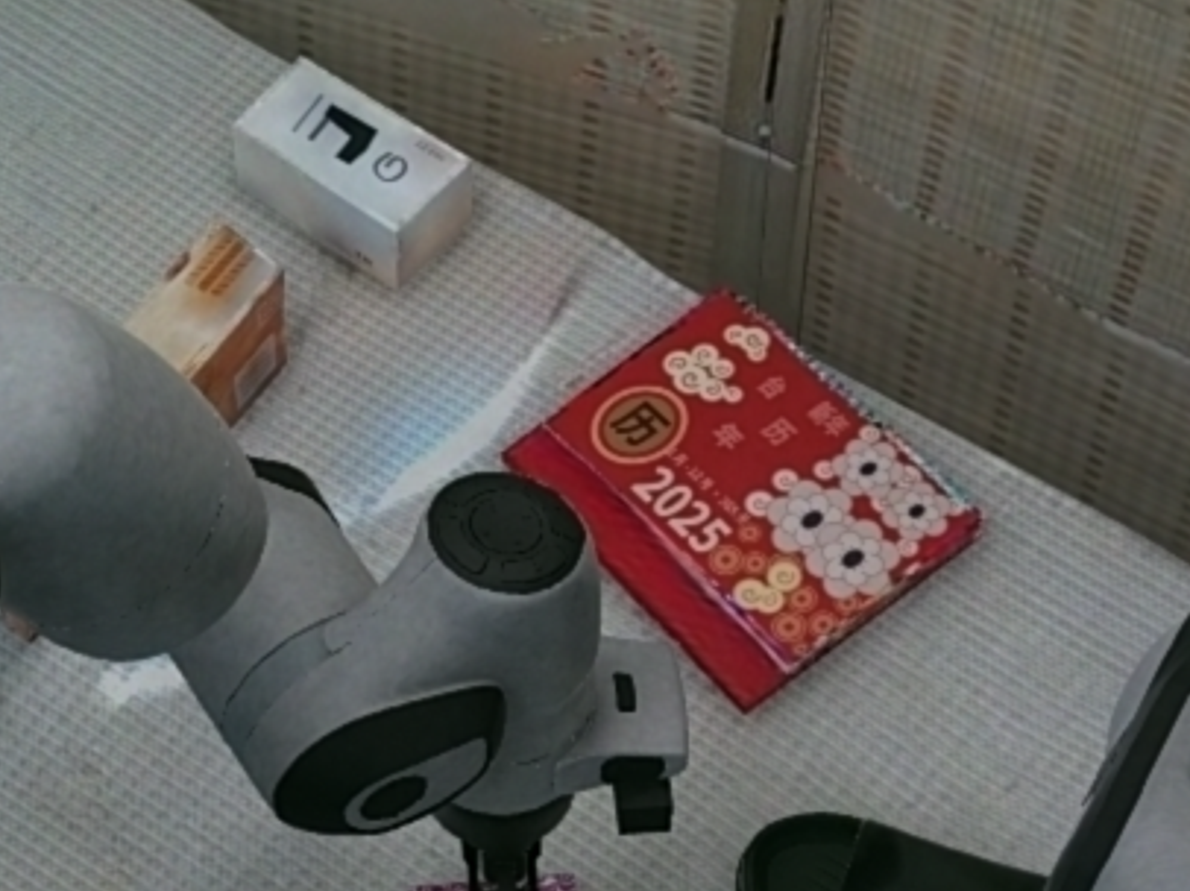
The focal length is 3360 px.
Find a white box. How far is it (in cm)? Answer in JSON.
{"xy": [332, 191], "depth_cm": 196.8}
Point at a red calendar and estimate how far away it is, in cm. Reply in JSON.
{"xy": [696, 485], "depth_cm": 189.8}
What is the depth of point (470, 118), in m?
2.240
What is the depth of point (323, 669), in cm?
144.2
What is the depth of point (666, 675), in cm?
158.6
